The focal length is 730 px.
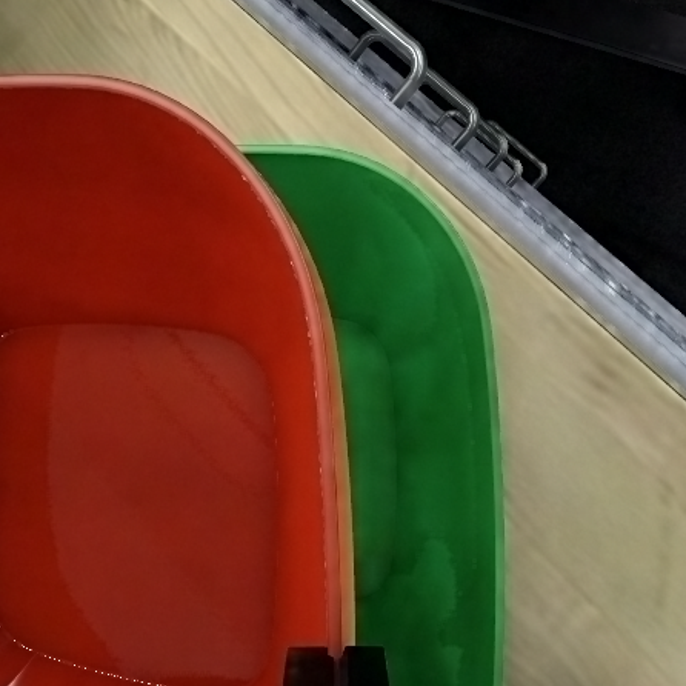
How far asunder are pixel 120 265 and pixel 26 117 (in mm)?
58

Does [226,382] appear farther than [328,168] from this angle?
Yes

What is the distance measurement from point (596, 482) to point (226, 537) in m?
0.12

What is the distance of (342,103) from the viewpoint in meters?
0.25

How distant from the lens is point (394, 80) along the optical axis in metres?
0.87

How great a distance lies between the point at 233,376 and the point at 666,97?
99.7 cm

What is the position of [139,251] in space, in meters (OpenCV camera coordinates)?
(-0.049, -0.022, 0.174)

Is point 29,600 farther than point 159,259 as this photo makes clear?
Yes

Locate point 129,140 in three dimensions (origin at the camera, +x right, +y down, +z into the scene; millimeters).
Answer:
(-38, -36, 128)

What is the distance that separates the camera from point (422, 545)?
23.5 cm

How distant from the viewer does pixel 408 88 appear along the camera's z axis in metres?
0.35

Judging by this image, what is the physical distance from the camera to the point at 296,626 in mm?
180

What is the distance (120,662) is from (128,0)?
23.3 centimetres

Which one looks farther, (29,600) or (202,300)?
(29,600)

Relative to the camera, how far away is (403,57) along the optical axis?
0.50m

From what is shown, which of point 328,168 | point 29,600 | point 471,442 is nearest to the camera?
point 328,168

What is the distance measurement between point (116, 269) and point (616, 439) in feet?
0.52

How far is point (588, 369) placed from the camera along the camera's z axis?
0.23m

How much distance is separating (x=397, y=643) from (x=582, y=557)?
0.07 m

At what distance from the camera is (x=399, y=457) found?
24.8 centimetres

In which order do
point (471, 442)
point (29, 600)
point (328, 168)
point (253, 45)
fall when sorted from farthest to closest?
point (253, 45), point (29, 600), point (471, 442), point (328, 168)

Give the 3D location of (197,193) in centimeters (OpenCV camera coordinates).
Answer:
(-2.9, -3.0, 14.1)

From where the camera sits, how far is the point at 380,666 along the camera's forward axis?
99mm
